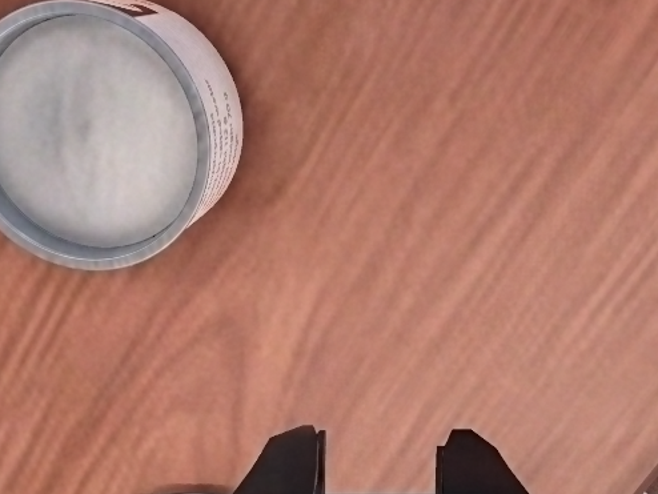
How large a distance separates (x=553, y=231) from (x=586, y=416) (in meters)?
0.055

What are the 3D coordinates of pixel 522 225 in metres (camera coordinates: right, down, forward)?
(0.052, -0.006, 0.268)

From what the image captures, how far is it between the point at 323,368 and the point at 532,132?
9.0 cm

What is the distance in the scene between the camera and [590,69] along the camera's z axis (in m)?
0.254

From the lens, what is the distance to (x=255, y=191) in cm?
27.9

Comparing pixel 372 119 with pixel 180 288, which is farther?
pixel 180 288

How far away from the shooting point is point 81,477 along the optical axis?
12.46 inches

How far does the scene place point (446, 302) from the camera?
27.8 centimetres

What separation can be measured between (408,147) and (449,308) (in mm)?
47

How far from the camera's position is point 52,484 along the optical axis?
319 mm

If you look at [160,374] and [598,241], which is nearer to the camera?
[598,241]

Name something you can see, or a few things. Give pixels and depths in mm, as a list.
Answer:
- round container (36, 143): 262 mm

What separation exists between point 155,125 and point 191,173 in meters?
0.015

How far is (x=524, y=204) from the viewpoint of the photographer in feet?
0.874

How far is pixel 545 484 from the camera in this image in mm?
288

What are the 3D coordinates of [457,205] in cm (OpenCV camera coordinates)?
(3.5, -1.1, 27.0)

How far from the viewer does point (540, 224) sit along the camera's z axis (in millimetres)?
267
